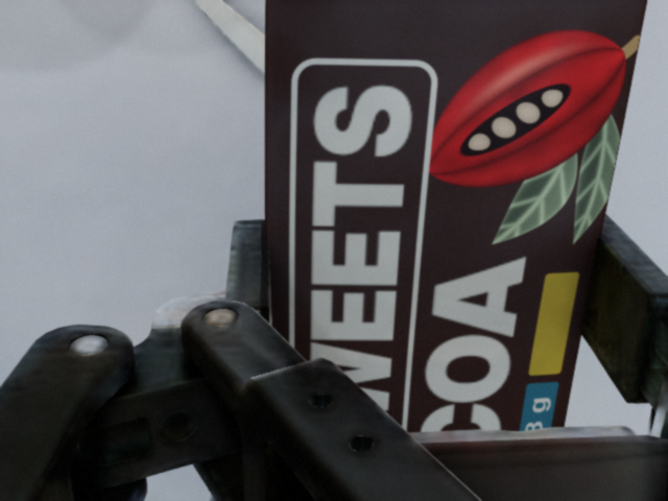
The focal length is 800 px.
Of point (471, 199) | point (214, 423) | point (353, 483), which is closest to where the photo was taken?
point (353, 483)

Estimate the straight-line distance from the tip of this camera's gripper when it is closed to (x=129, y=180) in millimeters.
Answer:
152

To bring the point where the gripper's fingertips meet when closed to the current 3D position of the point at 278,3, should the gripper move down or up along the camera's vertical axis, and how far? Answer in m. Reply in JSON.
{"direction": "up", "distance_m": 0.039}

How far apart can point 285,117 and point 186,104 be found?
0.509 ft

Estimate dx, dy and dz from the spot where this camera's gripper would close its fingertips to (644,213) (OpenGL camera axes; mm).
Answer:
(101, 13, -136)

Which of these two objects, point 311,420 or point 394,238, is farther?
point 394,238

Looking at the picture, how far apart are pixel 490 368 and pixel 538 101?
5.6cm

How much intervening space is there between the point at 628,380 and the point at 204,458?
7.4 centimetres

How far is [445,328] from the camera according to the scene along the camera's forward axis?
0.157m

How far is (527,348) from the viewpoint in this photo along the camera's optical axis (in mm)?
161

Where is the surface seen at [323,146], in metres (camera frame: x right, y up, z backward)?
(-0.002, 0.018, -0.139)

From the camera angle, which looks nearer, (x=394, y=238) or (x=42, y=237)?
(x=394, y=238)

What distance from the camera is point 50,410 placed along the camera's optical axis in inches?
3.85

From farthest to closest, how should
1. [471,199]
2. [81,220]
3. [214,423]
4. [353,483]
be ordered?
1. [81,220]
2. [471,199]
3. [214,423]
4. [353,483]

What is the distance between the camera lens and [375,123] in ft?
0.451

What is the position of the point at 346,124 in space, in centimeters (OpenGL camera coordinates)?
(0.2, 2.2, -13.7)

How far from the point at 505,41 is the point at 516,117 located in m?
0.013

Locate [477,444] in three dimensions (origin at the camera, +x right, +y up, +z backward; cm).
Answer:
(1.7, -2.3, -9.7)

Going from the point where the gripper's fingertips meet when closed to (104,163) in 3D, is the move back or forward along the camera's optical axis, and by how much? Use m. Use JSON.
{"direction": "forward", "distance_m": 0.116}

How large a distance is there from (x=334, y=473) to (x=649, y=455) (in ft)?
0.130

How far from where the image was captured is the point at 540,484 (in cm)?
9.0

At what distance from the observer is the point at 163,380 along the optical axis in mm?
114

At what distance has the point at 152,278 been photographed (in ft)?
0.998

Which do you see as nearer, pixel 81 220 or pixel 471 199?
pixel 471 199

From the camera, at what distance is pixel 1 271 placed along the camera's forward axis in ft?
0.984

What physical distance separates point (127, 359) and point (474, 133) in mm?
70

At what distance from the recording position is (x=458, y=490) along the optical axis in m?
0.079
